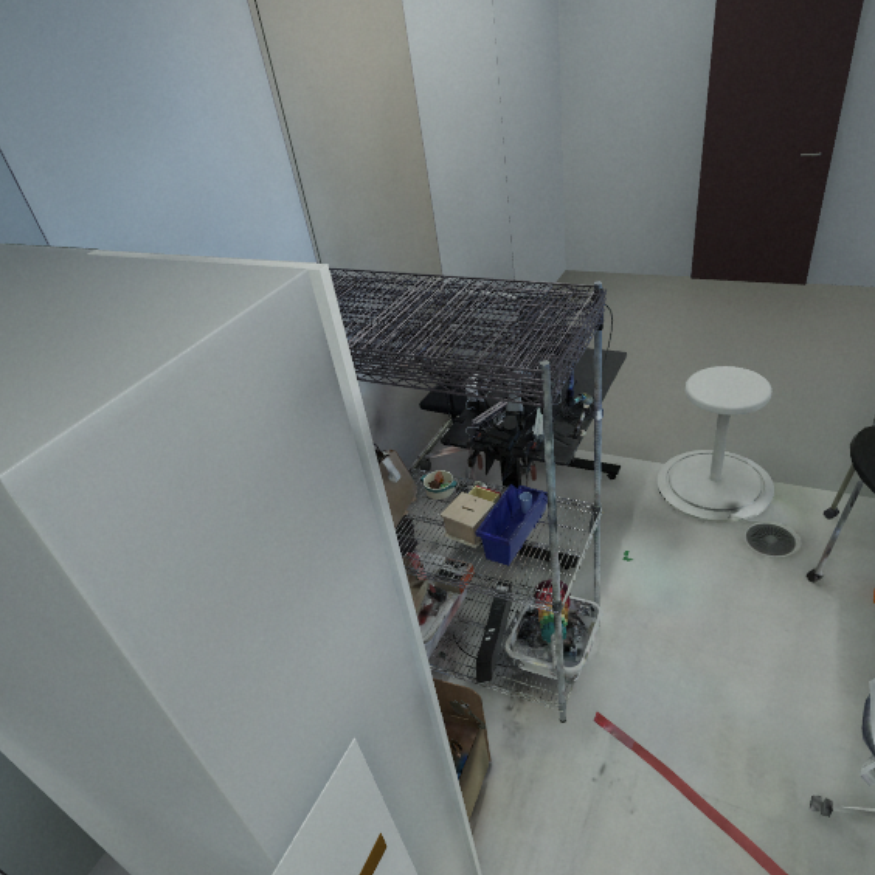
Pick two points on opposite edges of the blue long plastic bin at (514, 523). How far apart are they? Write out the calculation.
Actual size ≈ 16.5 cm
Edges: (491, 508), (529, 533)
Apparent size = √((529 − 491)² + (533 − 508)²) = 45 px
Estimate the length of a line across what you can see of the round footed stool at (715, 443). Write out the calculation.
Actual size ≈ 79.9 cm
Edges: (715, 366), (715, 522)
Apparent size = 522 − 366 = 156 px
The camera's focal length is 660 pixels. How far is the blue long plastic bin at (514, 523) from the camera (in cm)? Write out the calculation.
Distance = focal length × actual size / apparent size = 660 × 16.5 / 45 = 242.0 cm
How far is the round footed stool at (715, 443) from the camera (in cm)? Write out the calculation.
Distance = focal length × actual size / apparent size = 660 × 79.9 / 156 = 338.0 cm
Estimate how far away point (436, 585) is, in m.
2.873
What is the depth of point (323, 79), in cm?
280.3
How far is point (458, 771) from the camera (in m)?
2.264
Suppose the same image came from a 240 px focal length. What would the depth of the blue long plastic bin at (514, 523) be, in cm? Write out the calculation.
Distance = focal length × actual size / apparent size = 240 × 16.5 / 45 = 88.0 cm
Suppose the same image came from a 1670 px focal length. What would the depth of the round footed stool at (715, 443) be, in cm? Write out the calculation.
Distance = focal length × actual size / apparent size = 1670 × 79.9 / 156 = 855.3 cm
